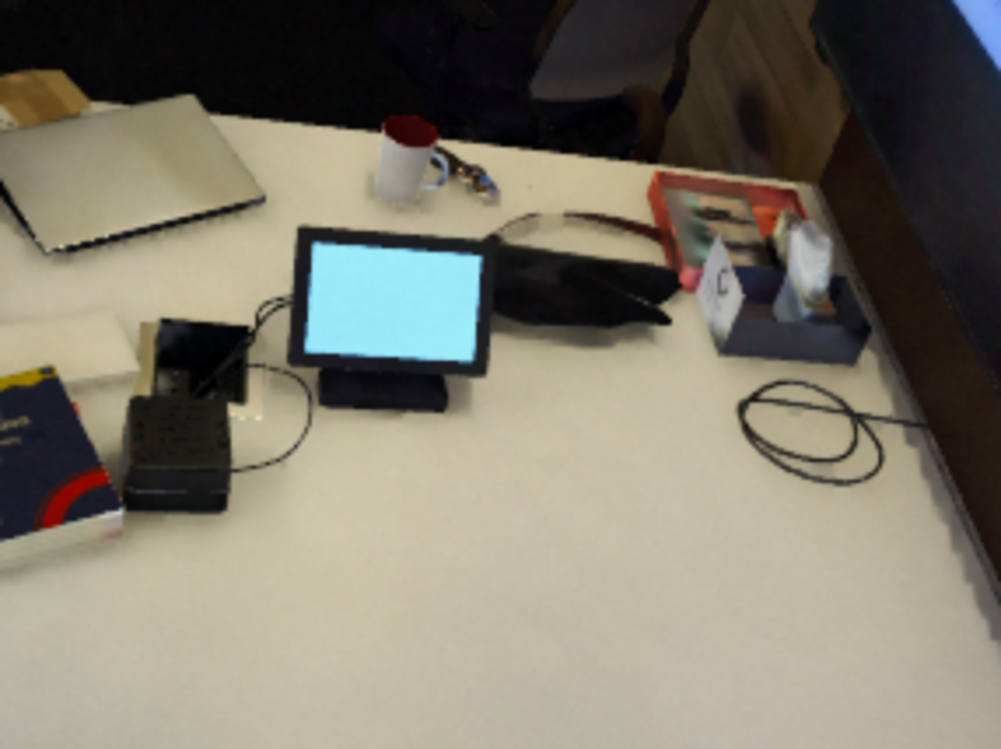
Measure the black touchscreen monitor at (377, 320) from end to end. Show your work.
True size ≈ 25.4 cm
Edges: (291, 314), (489, 329)
Apparent size = sqrt((489 - 291)^2 + (329 - 314)^2) = 199 px
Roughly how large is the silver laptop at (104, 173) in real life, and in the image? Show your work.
True size ≈ 33.8 cm
Edges: (0, 200), (226, 143)
Apparent size = sqrt((226 - 0)^2 + (200 - 143)^2) = 233 px
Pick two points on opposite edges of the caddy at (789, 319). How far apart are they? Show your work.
True size ≈ 25.2 cm
Edges: (697, 288), (864, 344)
Apparent size = sqrt((864 - 697)^2 + (344 - 288)^2) = 176 px
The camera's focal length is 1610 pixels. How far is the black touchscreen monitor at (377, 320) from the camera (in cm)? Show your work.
Depth = focal length * true size / apparent size = 1610 * 25.4 / 199 = 205.5 cm
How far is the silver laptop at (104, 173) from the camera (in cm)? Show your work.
Depth = focal length * true size / apparent size = 1610 * 33.8 / 233 = 233.6 cm
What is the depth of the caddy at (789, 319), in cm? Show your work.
Depth = focal length * true size / apparent size = 1610 * 25.2 / 176 = 230.5 cm
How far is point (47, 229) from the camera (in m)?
2.142
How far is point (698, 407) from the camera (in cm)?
219.4
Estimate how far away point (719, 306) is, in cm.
230.6
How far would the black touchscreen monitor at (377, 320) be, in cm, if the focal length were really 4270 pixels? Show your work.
Depth = focal length * true size / apparent size = 4270 * 25.4 / 199 = 545.0 cm
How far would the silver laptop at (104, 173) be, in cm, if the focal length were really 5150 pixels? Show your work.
Depth = focal length * true size / apparent size = 5150 * 33.8 / 233 = 747.1 cm
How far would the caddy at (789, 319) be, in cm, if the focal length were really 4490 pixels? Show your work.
Depth = focal length * true size / apparent size = 4490 * 25.2 / 176 = 642.9 cm
